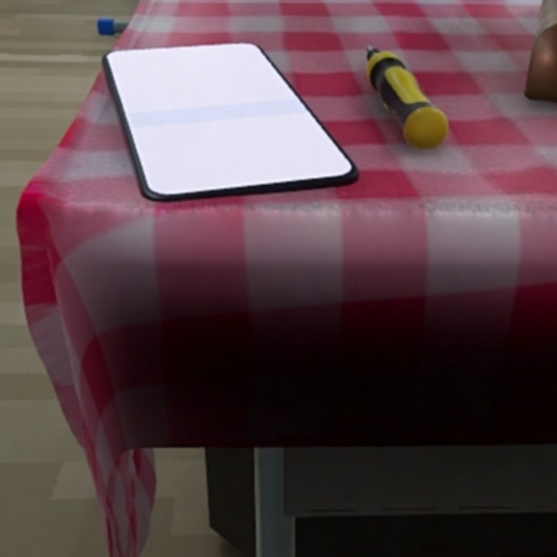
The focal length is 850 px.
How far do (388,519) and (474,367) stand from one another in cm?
77.6

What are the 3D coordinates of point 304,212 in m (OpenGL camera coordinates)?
(0.009, 0.022, -0.283)

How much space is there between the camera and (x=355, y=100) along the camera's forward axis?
0.39 metres

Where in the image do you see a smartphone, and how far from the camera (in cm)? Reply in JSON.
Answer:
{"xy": [262, 138], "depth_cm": 32.9}

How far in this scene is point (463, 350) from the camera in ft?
1.00

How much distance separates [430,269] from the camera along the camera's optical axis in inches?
11.19

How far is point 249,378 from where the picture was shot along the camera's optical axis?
0.31 metres

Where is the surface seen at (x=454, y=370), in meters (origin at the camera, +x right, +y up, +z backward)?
(0.065, -0.034, -0.309)

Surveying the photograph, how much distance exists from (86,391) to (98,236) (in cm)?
7.3

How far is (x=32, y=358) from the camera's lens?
150.0cm

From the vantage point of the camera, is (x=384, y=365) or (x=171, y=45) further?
(x=171, y=45)

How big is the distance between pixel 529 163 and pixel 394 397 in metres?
0.10

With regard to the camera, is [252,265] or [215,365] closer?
[252,265]

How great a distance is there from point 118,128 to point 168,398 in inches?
4.58

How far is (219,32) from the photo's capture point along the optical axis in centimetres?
47.2

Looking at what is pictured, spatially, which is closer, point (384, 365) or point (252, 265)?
point (252, 265)

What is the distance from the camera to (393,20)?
496mm

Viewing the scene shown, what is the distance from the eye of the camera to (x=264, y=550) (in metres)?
0.62
